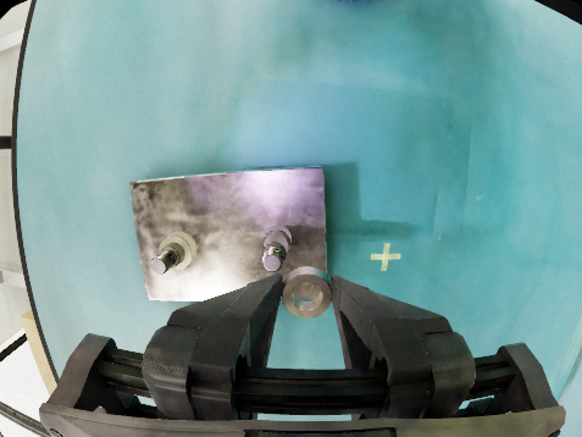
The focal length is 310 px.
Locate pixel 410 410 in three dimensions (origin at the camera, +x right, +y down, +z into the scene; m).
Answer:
(0.033, 0.053, 0.070)

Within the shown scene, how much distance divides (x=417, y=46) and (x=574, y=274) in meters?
0.311

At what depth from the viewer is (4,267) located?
1064mm

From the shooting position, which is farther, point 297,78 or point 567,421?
point 567,421

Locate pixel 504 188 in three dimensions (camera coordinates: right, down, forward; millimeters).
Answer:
(197, -28, 241)

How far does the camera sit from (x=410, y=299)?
0.863ft

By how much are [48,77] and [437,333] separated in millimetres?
370

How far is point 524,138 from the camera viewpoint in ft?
0.757

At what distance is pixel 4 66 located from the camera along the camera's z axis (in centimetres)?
88.7

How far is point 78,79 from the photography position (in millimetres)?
228

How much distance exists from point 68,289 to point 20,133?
0.178 metres

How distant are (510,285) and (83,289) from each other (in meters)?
0.440

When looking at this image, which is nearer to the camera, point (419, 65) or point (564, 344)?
point (419, 65)

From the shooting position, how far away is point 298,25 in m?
0.219

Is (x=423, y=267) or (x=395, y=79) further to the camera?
(x=423, y=267)

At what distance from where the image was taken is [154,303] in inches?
10.59

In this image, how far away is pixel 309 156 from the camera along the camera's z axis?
0.241m
